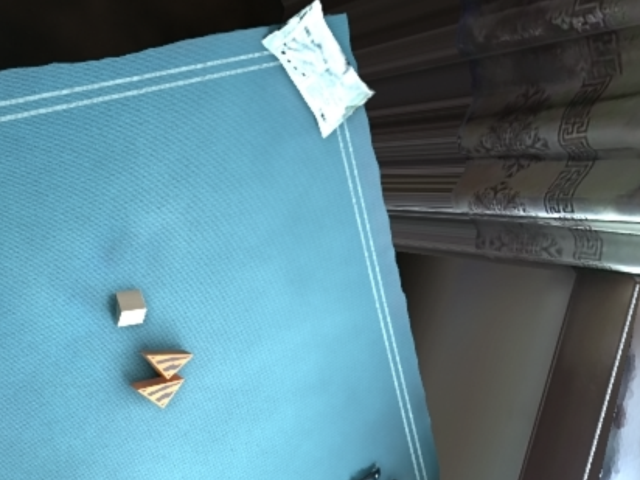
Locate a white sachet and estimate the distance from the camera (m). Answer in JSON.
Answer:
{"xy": [308, 72], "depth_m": 0.913}

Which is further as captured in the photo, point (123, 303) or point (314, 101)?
point (314, 101)

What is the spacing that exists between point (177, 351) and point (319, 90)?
38.1cm

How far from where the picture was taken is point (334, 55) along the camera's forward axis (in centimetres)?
92.9

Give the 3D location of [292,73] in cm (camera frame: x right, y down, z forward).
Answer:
(-3.5, -21.5, 90.7)

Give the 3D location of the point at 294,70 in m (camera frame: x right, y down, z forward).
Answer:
(-0.033, -0.219, 0.906)

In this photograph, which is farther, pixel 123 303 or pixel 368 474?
pixel 368 474

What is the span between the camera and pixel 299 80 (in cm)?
91.1

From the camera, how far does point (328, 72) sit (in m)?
0.925

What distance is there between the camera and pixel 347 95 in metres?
0.943

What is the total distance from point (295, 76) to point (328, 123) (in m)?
0.077

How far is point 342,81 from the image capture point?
93.7 centimetres

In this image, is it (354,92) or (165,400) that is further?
(354,92)

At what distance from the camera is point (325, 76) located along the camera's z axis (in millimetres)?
923

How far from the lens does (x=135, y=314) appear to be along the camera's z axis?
809 millimetres

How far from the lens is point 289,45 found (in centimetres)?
89.7

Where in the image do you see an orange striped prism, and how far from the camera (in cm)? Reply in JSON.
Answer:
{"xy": [156, 392], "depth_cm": 81.3}

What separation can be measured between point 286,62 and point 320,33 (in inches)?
2.49
